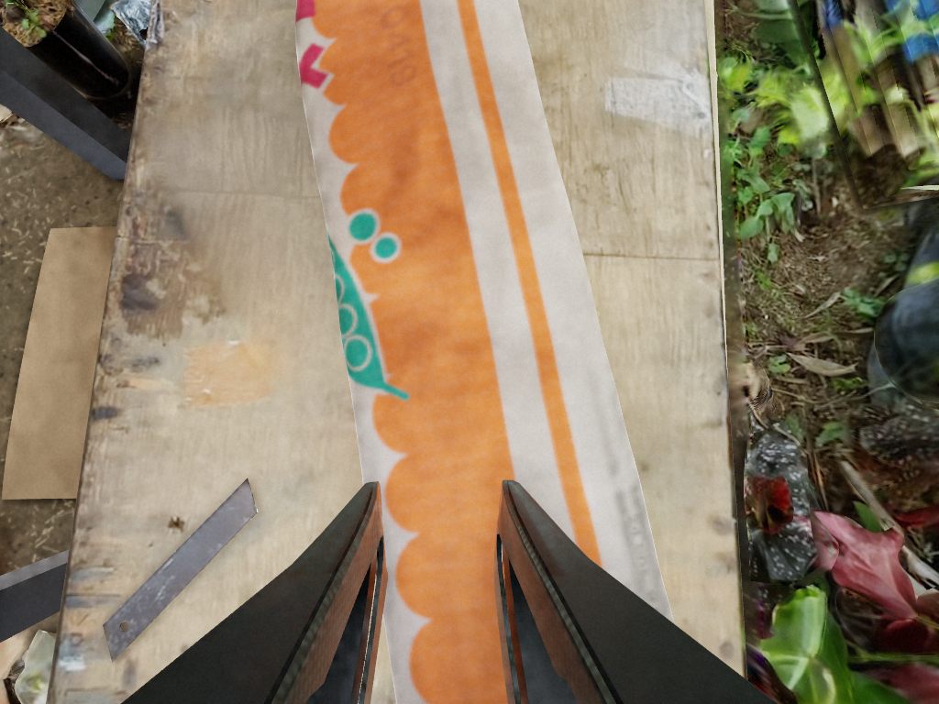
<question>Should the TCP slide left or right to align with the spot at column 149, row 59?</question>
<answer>Left.</answer>
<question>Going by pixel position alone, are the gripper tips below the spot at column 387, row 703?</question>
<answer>No.</answer>
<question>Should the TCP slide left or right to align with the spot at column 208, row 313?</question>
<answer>Left.</answer>
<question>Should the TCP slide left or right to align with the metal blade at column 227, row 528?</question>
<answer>Left.</answer>
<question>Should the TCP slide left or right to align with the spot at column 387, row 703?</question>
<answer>Left.</answer>
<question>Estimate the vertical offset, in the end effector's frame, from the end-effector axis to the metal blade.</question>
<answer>104 millimetres down.</answer>
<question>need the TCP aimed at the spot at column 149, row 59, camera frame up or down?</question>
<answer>Up.</answer>
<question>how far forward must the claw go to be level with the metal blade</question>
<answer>94 millimetres.</answer>
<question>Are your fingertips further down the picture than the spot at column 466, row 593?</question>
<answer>No.</answer>
